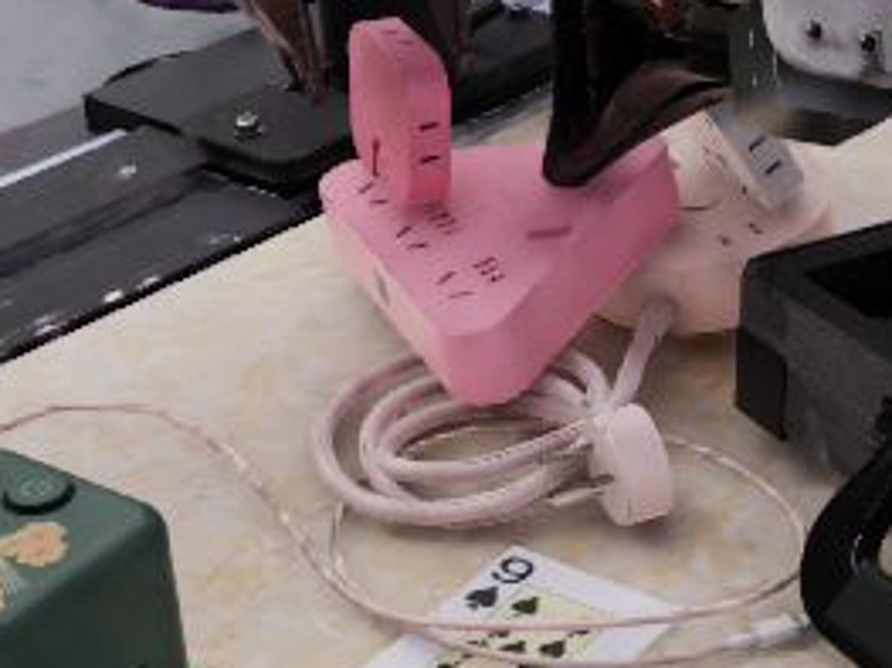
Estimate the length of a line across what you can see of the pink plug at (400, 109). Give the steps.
True size ≈ 6.9 cm
Opposite edges: (400, 16), (400, 203)
Size in pixels = 203 - 16 = 187 px
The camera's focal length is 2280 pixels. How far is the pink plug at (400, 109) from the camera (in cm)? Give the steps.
Depth = focal length * true size / size in pixels = 2280 * 6.9 / 187 = 84.1 cm
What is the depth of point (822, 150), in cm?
98.2
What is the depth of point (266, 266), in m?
0.910
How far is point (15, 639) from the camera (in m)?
0.442
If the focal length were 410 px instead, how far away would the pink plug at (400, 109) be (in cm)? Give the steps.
Depth = focal length * true size / size in pixels = 410 * 6.9 / 187 = 15.1 cm
